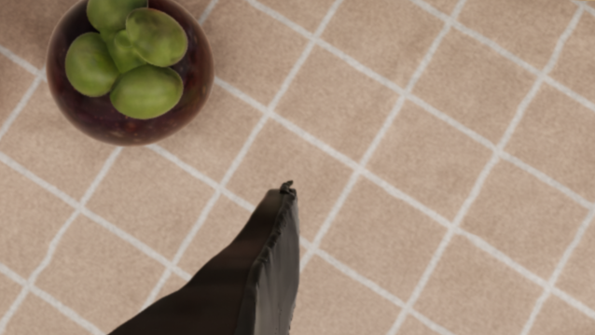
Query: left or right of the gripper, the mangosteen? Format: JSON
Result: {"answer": "left"}
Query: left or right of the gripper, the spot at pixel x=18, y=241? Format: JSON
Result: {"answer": "left"}
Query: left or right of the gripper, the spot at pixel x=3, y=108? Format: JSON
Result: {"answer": "left"}
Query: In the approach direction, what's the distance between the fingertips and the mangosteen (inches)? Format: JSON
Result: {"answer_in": 2.8}
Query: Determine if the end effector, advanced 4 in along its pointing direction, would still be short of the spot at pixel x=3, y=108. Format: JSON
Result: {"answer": true}
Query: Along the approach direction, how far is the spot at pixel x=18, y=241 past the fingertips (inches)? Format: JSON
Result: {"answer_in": 3.9}
